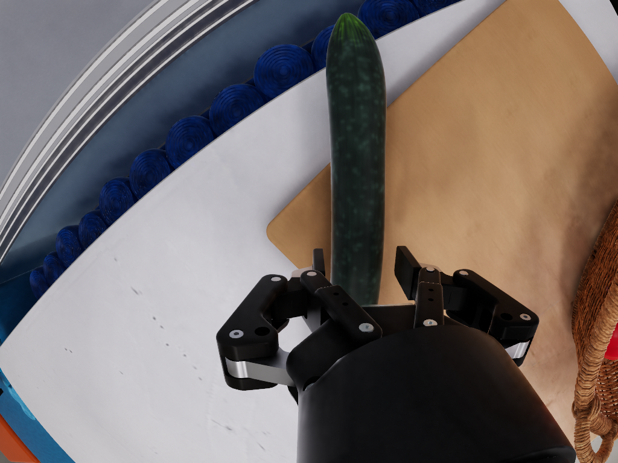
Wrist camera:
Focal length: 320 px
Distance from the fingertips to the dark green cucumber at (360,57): 13 cm.
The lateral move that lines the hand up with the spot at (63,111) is 35 cm left.
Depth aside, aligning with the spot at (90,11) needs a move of 26 cm left and 23 cm up.
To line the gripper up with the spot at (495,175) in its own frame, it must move 6 cm up.
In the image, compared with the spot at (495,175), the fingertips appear lower.
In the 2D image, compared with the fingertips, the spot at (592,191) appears higher.
